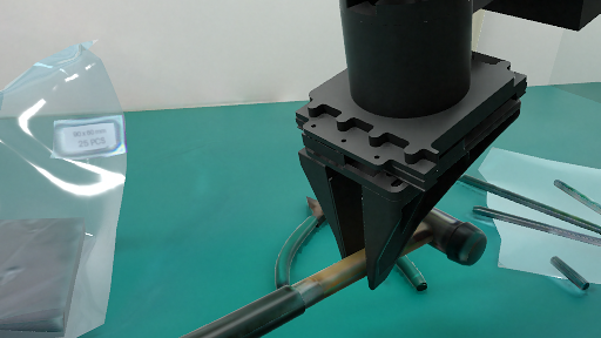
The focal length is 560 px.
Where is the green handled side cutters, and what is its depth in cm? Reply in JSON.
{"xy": [296, 235], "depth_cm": 46.7}
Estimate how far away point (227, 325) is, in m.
0.24
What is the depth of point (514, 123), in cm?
86.9
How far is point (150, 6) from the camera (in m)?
0.70
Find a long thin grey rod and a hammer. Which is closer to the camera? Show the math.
Long thin grey rod: at (580, 236), depth ≈ 51.9 cm
Hammer: at (245, 325), depth ≈ 24.8 cm
Depths: 24.8 < 51.9
Closer: hammer
